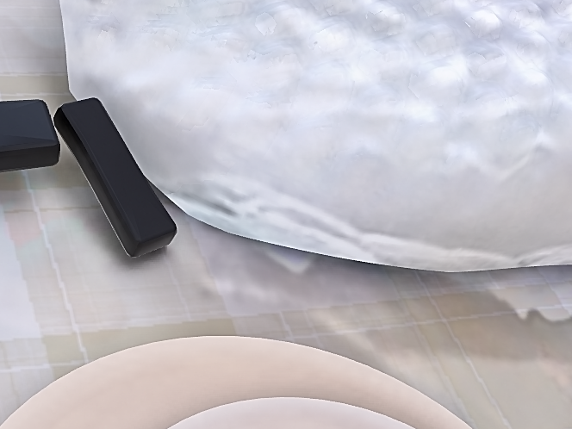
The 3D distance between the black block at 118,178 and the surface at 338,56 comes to ten centimetres.
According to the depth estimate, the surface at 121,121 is forty-nine centimetres from the camera.
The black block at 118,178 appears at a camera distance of forty-six centimetres.
